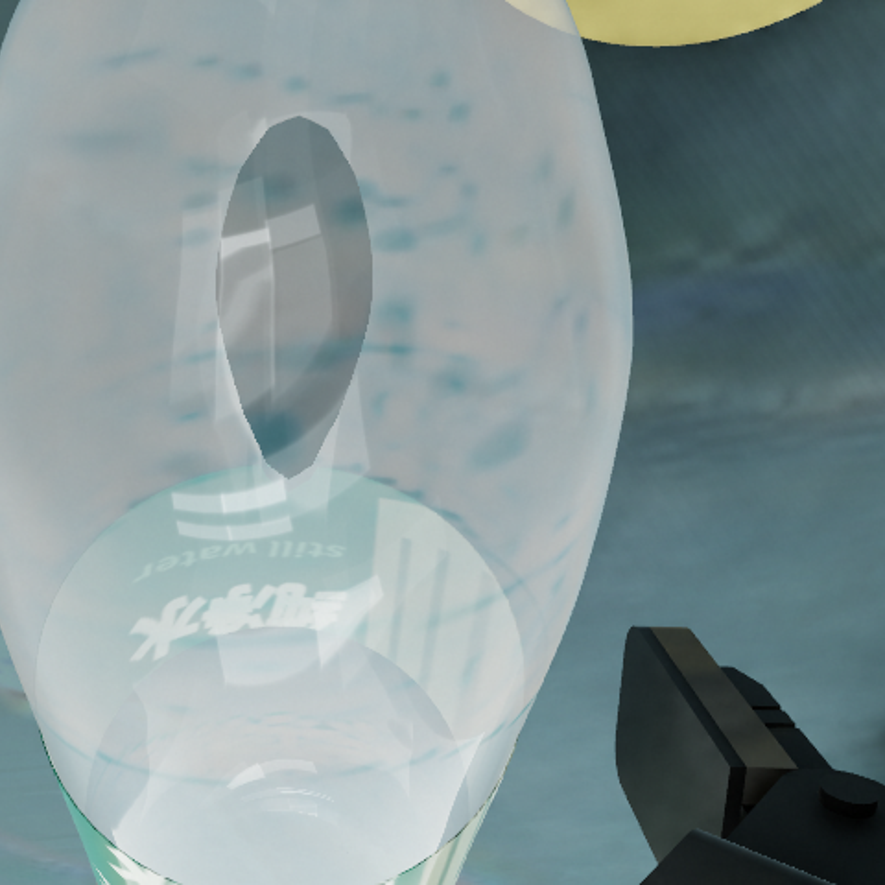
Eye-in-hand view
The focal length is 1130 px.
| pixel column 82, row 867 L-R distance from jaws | 6.1 cm left. |
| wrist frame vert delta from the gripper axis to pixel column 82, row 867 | 11.8 cm down. |
